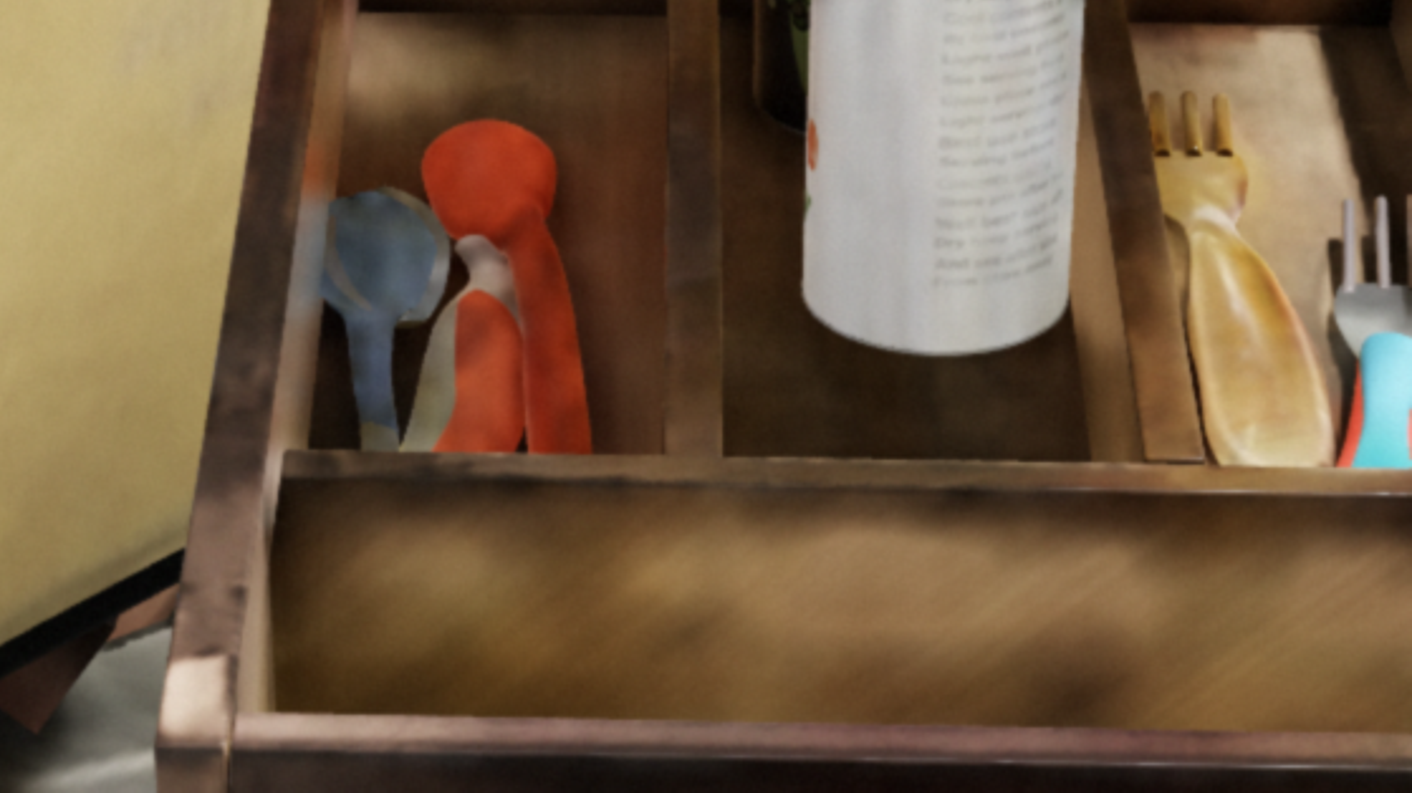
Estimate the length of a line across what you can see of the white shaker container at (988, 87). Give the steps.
Actual span: about 4.1 cm
Opposite edges: (808, 71), (1080, 79)
Span in the image = sqrt((1080 - 808)^2 + (79 - 71)^2) = 272 px
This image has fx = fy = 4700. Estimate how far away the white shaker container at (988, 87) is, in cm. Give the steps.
Distance = focal length * actual span / span in the image = 4700 * 4.1 / 272 = 70.8 cm
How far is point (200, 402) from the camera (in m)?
1.236
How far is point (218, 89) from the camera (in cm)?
119.4
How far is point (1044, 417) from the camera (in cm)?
78.3
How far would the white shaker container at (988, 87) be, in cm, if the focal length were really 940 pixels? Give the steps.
Distance = focal length * actual span / span in the image = 940 * 4.1 / 272 = 14.2 cm
